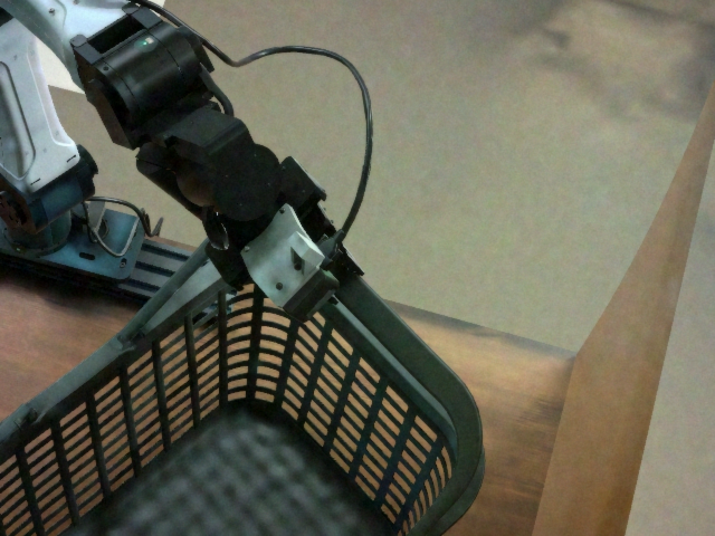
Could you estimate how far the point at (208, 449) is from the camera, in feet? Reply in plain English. It's about 6.4 ft away.
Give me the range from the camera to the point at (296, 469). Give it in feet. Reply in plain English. Roughly 6.4 ft.
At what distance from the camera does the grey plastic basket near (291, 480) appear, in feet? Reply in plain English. Close to 6.4 ft.
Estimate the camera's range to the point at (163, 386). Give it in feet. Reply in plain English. Close to 6.0 ft.
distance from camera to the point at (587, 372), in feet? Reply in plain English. Maybe 6.3 ft.
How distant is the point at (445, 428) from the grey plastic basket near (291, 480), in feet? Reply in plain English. Looks like 0.9 ft.
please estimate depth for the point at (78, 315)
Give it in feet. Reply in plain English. It's about 6.6 ft away.
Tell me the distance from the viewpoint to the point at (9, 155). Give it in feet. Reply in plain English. Around 6.1 ft.
